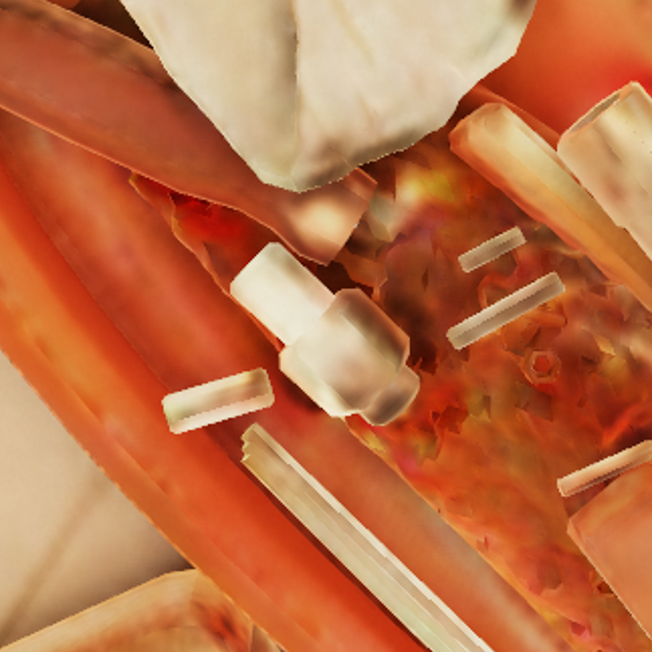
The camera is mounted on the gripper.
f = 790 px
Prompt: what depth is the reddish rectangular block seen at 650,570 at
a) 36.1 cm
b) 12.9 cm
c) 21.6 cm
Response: b

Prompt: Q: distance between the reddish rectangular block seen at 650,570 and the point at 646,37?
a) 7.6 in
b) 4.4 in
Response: b

